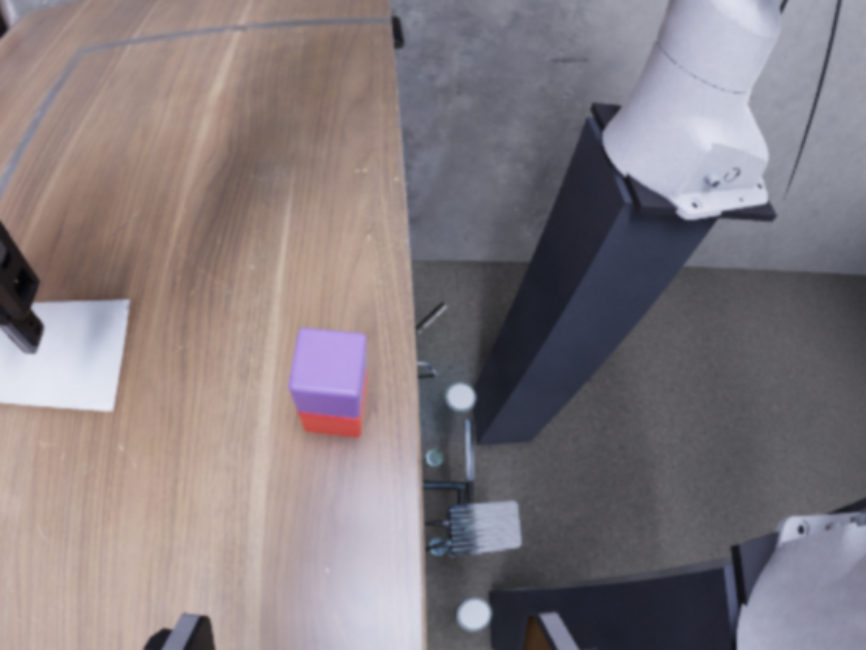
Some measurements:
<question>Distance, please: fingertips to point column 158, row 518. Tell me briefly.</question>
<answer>My estimate: 26.0 cm.</answer>
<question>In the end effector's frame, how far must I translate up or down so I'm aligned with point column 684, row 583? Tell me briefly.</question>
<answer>It's 15.7 cm down.</answer>
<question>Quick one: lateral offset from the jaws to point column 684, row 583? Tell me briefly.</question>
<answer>Probably 27.5 cm right.</answer>
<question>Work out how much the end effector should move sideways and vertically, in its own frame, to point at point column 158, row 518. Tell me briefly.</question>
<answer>Go 14.8 cm left and 6.7 cm down.</answer>
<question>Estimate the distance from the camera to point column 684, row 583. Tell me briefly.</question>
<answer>34.2 cm.</answer>
